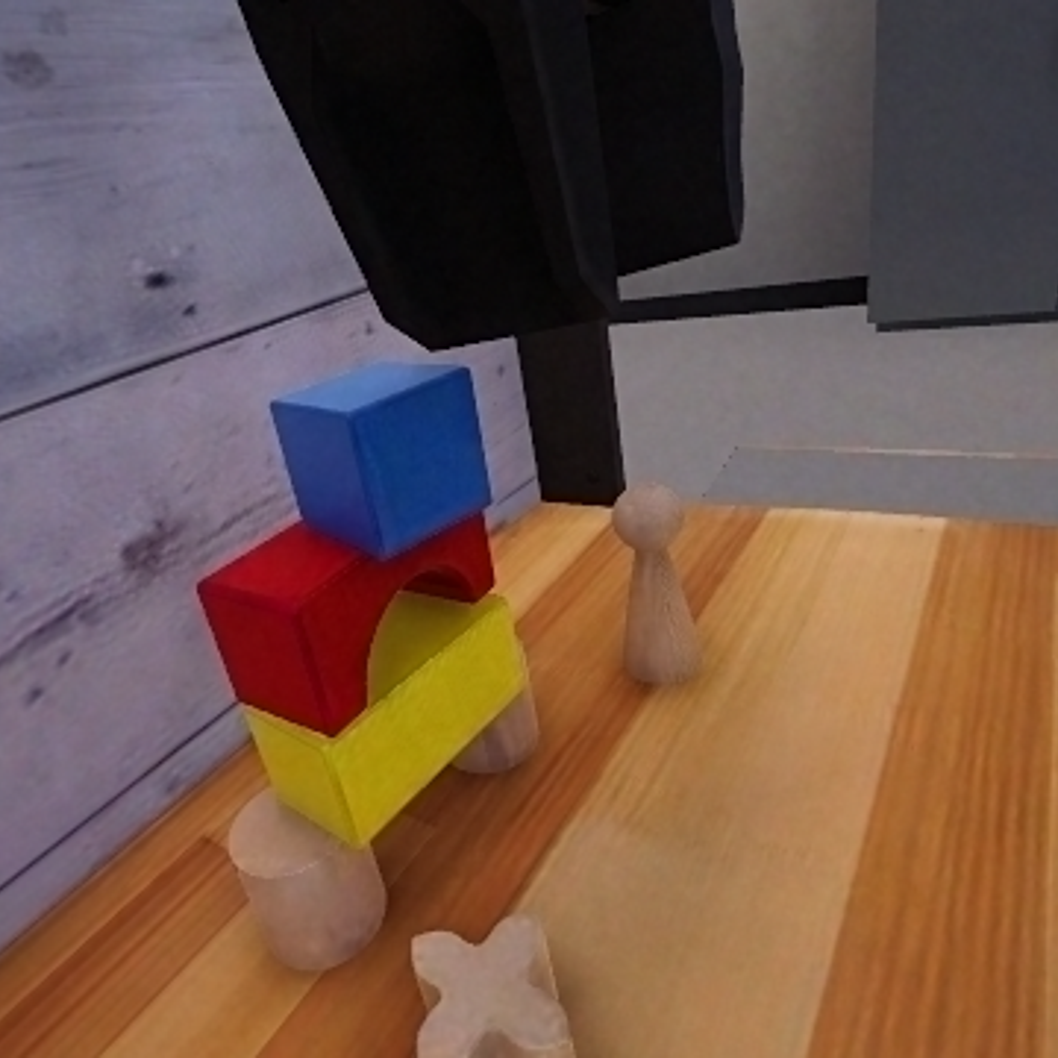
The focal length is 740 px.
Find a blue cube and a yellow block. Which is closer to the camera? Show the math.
Blue cube: pixel (389, 451), depth ≈ 13.1 cm
Yellow block: pixel (433, 715), depth ≈ 16.2 cm
Depths: 13.1 < 16.2
Closer: blue cube
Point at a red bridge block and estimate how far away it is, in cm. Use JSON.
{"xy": [286, 615], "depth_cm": 13.0}
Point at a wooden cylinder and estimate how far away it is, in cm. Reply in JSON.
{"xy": [324, 924], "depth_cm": 15.8}
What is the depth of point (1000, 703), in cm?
18.9
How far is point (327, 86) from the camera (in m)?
0.071
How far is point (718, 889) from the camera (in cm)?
16.0
